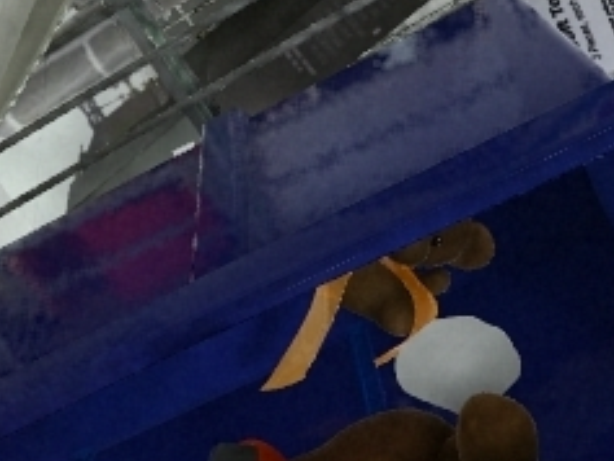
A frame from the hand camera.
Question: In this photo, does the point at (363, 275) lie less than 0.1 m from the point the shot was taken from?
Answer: No

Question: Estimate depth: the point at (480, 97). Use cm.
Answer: The point at (480, 97) sits about 26 cm away.

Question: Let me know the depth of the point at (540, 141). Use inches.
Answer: 8 in or so.

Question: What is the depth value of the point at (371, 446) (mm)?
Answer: 157 mm from the camera.

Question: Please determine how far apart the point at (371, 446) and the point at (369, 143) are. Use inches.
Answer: Roughly 5 in in a straight line.

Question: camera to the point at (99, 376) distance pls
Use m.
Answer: 0.23 m from the camera.

